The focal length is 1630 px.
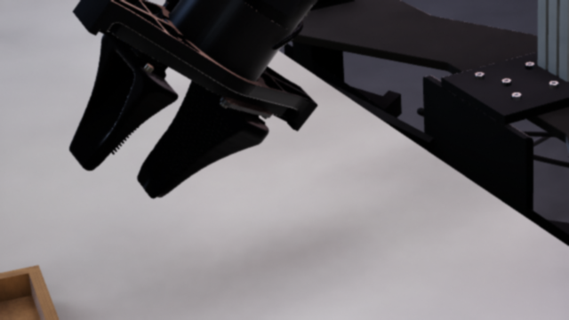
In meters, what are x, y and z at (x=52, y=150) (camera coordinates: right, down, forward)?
(-0.184, -0.007, 1.294)

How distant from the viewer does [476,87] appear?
4.274 feet

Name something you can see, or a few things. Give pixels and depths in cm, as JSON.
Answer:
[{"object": "wooden tray wall", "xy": [13, 279], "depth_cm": 106.7}]

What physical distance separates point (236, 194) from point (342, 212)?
0.09m

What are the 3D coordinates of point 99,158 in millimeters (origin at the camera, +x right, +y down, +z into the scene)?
(-96, -1, 849)

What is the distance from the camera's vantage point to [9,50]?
1493 mm

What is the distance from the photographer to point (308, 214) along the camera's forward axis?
1169 mm

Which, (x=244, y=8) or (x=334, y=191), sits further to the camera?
(x=334, y=191)

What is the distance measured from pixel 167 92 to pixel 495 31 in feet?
2.16

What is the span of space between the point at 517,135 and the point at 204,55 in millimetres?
470

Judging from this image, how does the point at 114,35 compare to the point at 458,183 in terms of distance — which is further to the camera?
the point at 458,183

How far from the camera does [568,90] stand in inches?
50.65

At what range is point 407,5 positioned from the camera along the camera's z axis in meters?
1.50

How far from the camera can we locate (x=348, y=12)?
1493 mm

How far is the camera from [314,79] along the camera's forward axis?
4.552 ft

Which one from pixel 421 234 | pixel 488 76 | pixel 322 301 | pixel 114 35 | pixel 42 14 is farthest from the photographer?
pixel 42 14

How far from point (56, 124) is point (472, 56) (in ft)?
1.16

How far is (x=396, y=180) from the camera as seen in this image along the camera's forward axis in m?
1.21
